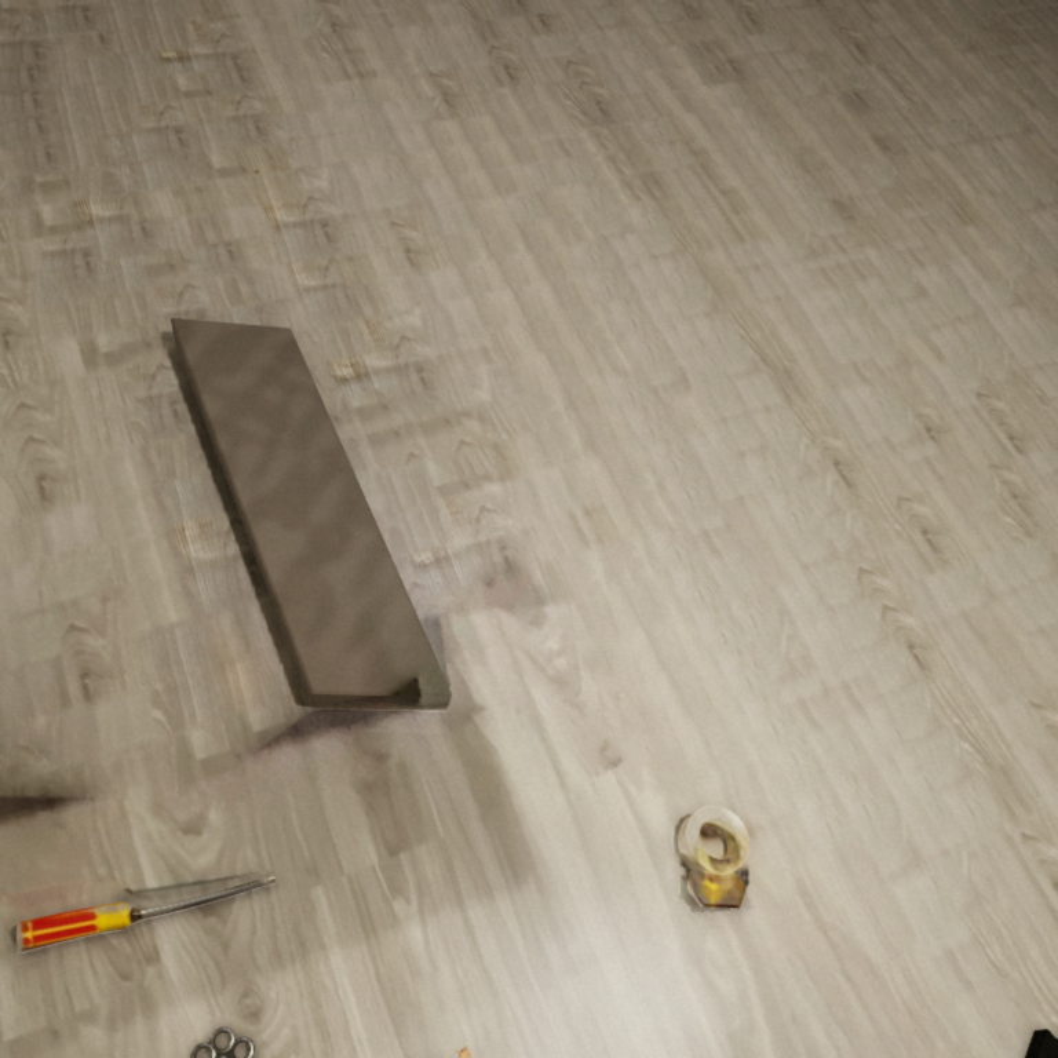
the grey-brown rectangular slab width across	5.8 in
